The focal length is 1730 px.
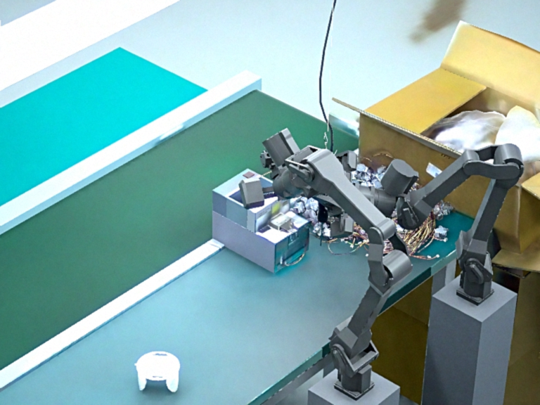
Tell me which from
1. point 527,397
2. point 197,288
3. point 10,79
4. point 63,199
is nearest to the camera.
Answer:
point 10,79

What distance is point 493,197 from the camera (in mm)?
3797

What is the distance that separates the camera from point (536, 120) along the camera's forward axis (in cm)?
428.0

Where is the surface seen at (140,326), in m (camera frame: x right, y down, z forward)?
(-0.287, 0.276, 3.855)

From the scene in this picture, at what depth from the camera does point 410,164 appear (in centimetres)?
426.9

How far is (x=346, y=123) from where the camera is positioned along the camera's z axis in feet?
14.84

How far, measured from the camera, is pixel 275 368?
3747 millimetres

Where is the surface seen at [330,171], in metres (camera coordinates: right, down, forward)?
(0.120, -0.061, 3.447)

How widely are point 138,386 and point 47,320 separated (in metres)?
0.30

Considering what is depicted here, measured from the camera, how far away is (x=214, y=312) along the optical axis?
3.90 metres

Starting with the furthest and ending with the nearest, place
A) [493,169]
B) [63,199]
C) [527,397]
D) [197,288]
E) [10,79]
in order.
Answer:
[527,397] → [63,199] → [197,288] → [493,169] → [10,79]

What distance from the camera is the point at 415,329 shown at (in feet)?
15.22

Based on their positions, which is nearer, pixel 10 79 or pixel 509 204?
pixel 10 79

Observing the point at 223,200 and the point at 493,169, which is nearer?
the point at 493,169

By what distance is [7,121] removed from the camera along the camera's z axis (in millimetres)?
4538

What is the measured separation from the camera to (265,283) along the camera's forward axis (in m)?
3.99

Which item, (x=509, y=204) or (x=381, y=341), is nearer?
(x=509, y=204)

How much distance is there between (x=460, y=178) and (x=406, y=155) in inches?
19.97

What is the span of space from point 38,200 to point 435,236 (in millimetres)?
963

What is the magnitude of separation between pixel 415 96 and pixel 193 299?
2.862 ft

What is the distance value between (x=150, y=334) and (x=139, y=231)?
15.16 inches

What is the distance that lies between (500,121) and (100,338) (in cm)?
122.0

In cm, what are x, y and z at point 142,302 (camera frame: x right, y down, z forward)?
(-28.9, 22.7, 392.5)
